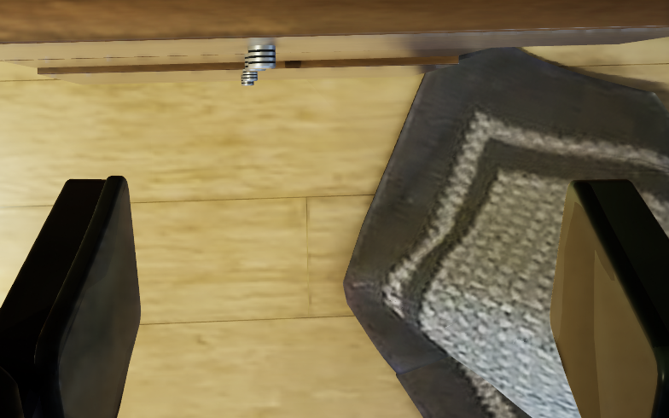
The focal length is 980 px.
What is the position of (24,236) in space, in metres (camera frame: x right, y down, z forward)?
(-0.342, 0.031, 1.067)

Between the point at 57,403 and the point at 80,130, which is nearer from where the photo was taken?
the point at 57,403

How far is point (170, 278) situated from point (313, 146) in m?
0.218

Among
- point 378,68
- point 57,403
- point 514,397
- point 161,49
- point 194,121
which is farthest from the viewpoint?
point 194,121

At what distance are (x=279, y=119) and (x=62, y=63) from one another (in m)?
0.379

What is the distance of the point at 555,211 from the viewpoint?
1.033m

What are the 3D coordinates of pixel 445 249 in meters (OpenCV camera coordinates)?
(0.117, 0.043, 1.036)

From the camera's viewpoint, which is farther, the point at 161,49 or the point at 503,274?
the point at 503,274

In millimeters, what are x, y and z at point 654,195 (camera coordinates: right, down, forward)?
(317, -13, 981)

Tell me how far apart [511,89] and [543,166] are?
94 mm

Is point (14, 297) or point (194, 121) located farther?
point (194, 121)

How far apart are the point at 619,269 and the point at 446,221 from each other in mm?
958

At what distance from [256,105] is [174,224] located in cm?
16.1

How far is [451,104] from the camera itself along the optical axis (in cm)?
108.6

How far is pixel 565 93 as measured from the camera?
1.075 m

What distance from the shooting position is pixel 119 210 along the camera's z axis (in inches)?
4.36

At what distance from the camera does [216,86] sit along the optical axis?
3.509ft

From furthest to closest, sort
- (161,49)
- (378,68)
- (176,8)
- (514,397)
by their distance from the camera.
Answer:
(514,397) → (378,68) → (161,49) → (176,8)

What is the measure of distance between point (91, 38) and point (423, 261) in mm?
731

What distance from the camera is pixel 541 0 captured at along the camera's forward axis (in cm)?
35.0

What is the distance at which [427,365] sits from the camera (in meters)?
1.090

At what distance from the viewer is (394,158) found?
1086 mm

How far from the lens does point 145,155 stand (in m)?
1.070
